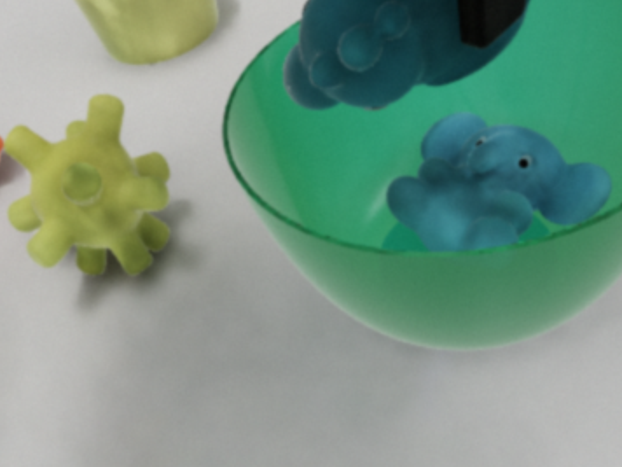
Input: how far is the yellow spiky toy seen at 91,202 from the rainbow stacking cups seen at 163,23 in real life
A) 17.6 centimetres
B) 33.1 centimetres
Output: A)
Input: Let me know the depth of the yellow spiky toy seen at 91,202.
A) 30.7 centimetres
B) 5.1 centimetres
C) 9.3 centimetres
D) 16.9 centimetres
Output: A)
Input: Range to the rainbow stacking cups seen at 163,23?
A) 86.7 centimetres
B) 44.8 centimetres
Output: B)
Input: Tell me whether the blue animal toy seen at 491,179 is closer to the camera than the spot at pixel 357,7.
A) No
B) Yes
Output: A)
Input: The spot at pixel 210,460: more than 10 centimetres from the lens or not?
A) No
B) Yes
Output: B)
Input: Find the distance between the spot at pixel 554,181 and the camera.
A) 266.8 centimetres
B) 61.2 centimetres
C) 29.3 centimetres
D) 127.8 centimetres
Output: C)
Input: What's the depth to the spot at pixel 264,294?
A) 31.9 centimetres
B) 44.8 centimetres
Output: A)
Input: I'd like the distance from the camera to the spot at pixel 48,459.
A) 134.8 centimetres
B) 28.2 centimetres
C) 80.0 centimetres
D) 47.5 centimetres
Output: B)
